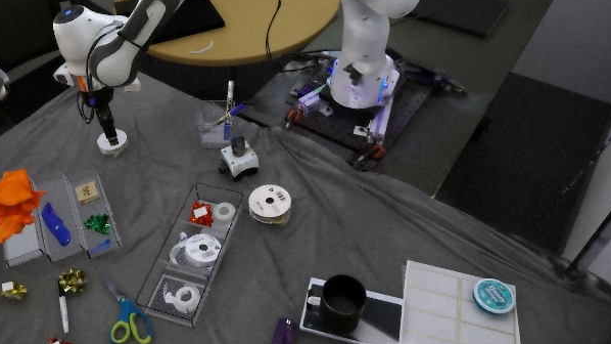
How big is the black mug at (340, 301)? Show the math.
Actual size ≈ 11.2 cm
Endpoints: (319, 320), (361, 283)
Size in the image = √((361 − 319)² + (320 − 283)²) = 56 px
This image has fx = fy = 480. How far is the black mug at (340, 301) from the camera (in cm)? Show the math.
Depth = focal length × actual size ÷ size in the image = 480 × 11.2 ÷ 56 = 96.0 cm
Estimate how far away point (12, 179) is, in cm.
112.0
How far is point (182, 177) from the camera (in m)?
1.268
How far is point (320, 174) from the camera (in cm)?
124.3
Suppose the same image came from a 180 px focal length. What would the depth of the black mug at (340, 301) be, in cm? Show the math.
Depth = focal length × actual size ÷ size in the image = 180 × 11.2 ÷ 56 = 36.0 cm
